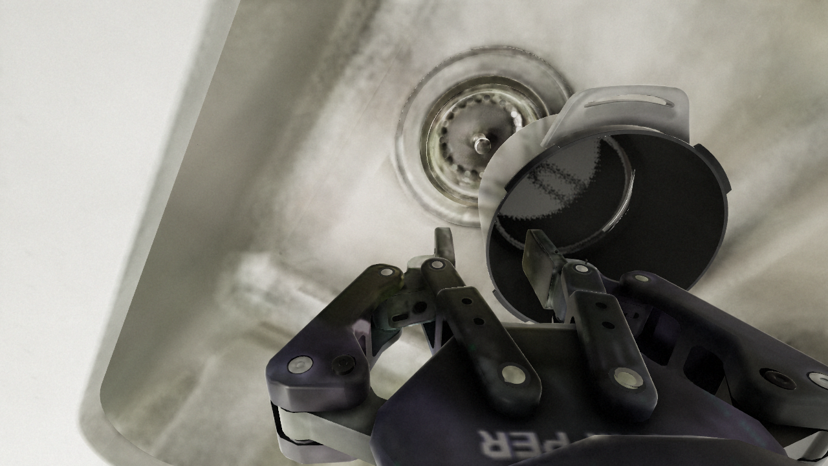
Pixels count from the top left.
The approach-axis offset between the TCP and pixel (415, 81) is 7.2 centimetres.
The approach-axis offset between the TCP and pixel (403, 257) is 8.3 centimetres.
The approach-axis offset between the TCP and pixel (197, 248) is 0.6 centimetres.
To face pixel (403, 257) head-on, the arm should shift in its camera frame down.
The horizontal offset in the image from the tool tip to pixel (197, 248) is 15.0 centimetres to the left.
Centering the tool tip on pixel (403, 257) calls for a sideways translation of 4.5 centimetres to the left.
